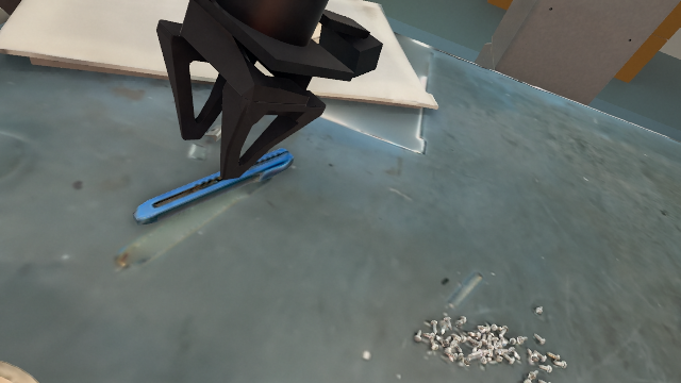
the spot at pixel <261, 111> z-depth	210 mm
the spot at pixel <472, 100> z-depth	499 mm
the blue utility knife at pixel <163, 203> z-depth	266 mm
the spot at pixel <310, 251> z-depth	282 mm
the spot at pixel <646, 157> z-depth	525 mm
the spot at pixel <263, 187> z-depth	309 mm
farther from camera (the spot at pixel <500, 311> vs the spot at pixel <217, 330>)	the spot at pixel <500, 311>
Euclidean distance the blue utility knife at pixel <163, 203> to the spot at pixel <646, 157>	588 mm
